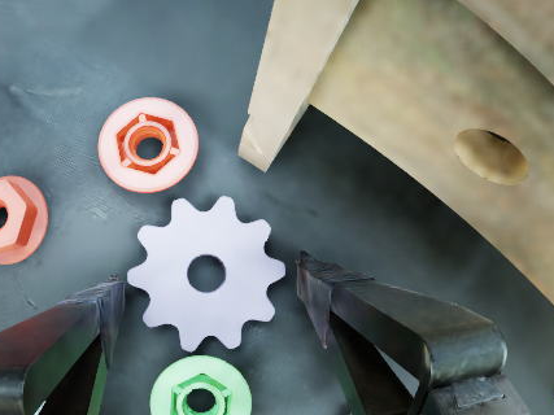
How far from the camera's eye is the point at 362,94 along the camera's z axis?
0.090 metres

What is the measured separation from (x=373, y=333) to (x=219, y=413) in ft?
0.212

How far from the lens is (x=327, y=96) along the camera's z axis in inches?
3.92

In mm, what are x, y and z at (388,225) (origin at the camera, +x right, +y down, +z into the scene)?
(44, 6, 166)

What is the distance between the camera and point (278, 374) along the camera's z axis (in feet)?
0.492

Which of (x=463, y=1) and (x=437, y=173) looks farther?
(x=437, y=173)

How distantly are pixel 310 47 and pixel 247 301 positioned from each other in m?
0.092

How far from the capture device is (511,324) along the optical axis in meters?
0.171

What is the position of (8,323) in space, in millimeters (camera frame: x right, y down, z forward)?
(-99, 42, 135)

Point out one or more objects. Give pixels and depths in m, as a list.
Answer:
- purple gear (169, 253): 0.141 m
- red round nut (136, 114): 0.143 m
- green round nut (226, 385): 0.134 m
- red toy fastener (3, 189): 0.130 m

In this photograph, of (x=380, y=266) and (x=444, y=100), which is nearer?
(x=444, y=100)

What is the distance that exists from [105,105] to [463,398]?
0.494 feet

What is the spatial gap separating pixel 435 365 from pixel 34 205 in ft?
0.454

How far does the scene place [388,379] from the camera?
0.374 feet

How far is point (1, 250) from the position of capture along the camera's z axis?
0.132m

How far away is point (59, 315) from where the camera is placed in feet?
0.323

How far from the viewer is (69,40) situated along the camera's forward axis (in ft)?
0.514

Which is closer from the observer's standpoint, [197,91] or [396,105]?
[396,105]
